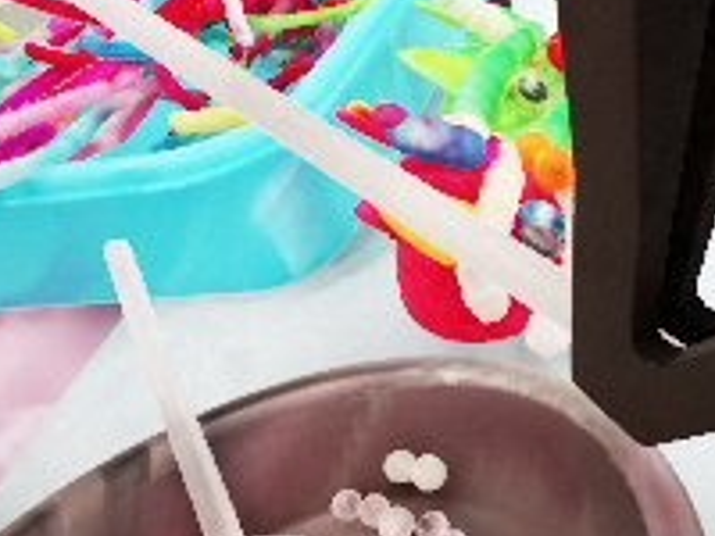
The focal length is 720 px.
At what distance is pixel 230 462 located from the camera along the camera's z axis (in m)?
0.184

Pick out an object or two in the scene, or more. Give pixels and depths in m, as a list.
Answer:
- translucent glue stick (187, 437): 0.177 m

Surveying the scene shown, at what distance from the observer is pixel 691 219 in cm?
8.0

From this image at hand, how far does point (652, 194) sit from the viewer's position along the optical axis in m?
0.069

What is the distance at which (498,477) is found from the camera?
15.8 cm

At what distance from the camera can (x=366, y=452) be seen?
0.589 ft

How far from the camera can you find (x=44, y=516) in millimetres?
171

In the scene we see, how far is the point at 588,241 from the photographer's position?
7.7cm

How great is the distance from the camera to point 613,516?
4.66 inches
